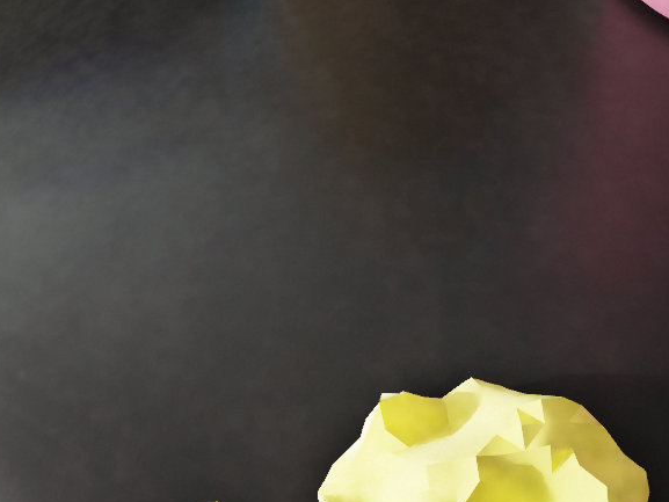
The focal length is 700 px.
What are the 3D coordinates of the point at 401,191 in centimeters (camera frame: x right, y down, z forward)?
(1.4, -1.3, 15.1)

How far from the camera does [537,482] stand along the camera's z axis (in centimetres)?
8.0

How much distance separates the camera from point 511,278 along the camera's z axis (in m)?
0.137

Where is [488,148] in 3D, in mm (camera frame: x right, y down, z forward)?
(34, -23, 152)

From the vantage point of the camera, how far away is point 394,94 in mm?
165

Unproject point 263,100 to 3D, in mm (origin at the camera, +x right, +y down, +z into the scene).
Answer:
(-18, -38, 172)

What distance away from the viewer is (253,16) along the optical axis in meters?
0.189

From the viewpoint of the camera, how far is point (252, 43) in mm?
183

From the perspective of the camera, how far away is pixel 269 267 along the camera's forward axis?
5.87 inches

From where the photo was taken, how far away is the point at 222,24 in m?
0.190

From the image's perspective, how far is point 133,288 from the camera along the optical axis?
6.07 inches

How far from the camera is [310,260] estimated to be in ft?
0.485
